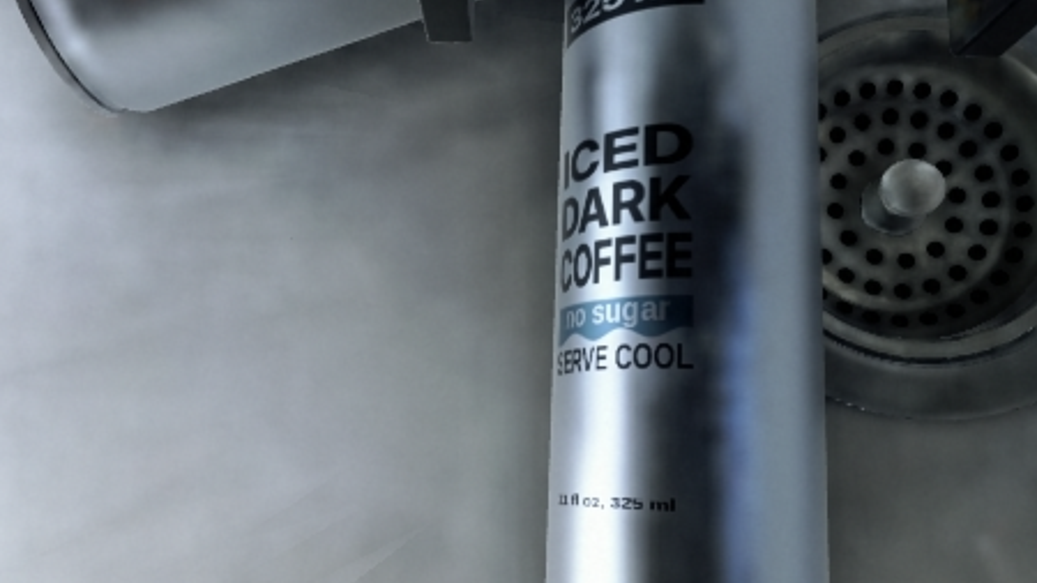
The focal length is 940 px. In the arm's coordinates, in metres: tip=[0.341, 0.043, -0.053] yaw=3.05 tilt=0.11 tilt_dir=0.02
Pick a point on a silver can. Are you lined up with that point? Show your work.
Silver can: at (678, 123)
Where the gripper would land: (690, 74)
Error right in the image ≈ -0.002 m
Error up in the image ≈ -0.010 m
Image right, in the arm's axes = (cos(yaw), sin(yaw)) = (cos(3.05), sin(3.05)) = (-0.996, 0.091)
Image up, in the arm's axes = (-sin(yaw), cos(yaw)) = (-0.091, -0.996)
Move = error right × image right + error up × image up = -0.002 × (-0.996, 0.091) + (-0.010) × (-0.091, -0.996) = (0.003, 0.010) m
Target = tip + move = (0.341, 0.043) + (0.003, 0.010) = (0.344, 0.053) m
Length of the move = √(0.003² + 0.010²) = 0.010 m
Lined up (within 0.02 m)? 0.010 < 0.02, so yes
